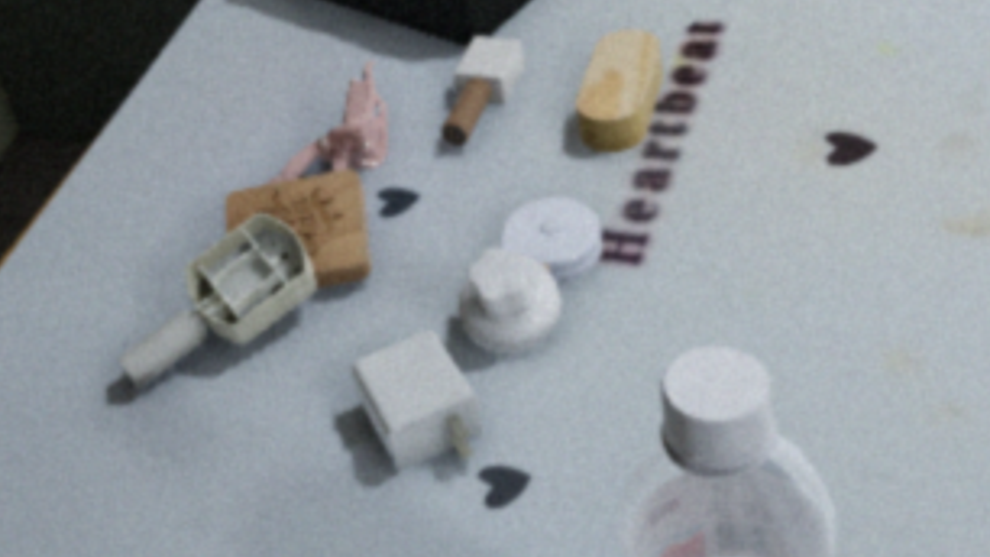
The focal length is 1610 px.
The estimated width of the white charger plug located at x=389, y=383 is 4.6 centimetres.
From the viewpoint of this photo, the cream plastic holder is 82.0 centimetres away.
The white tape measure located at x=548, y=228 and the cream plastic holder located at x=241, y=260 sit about 15.7 centimetres from each other.
